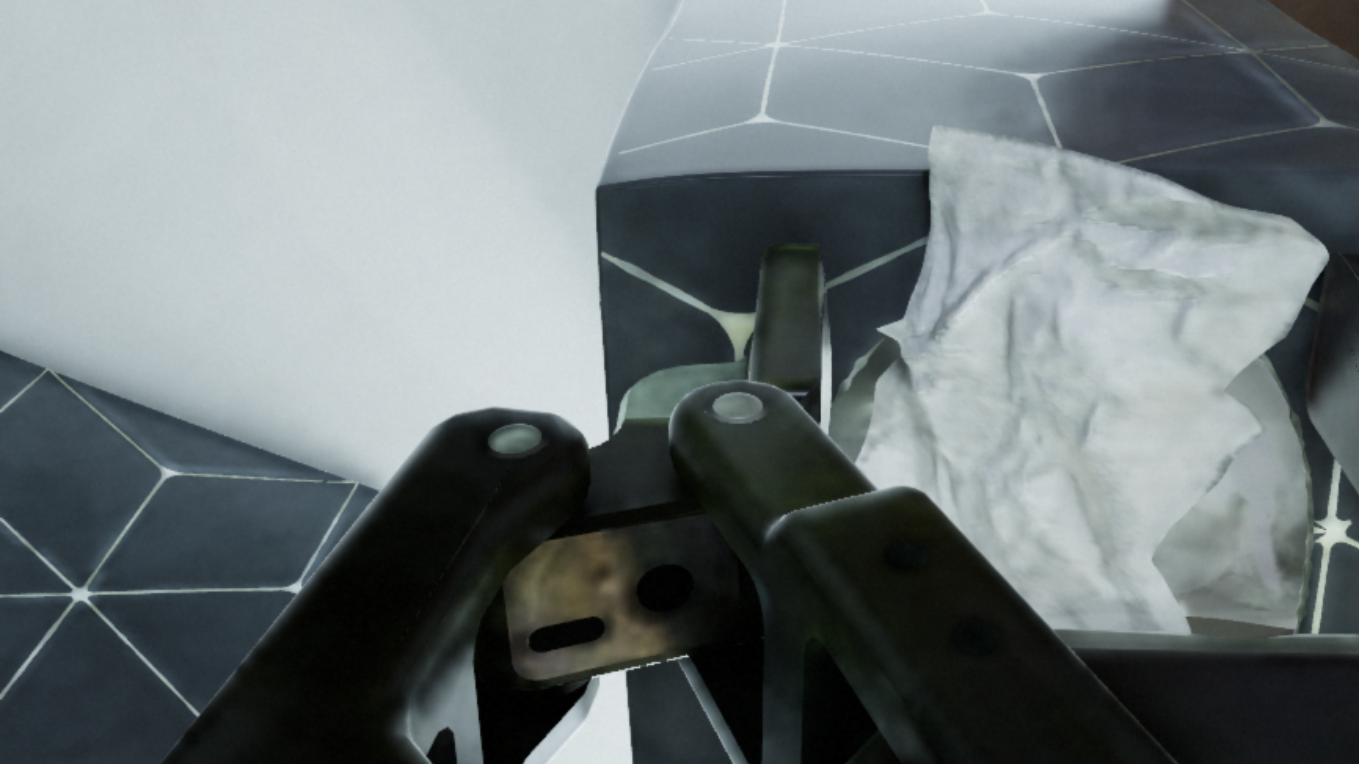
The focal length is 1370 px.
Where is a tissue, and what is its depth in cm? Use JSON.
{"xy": [1108, 322], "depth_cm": 14.3}
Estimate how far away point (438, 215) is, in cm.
30.4
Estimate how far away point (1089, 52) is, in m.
0.213
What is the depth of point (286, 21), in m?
0.288
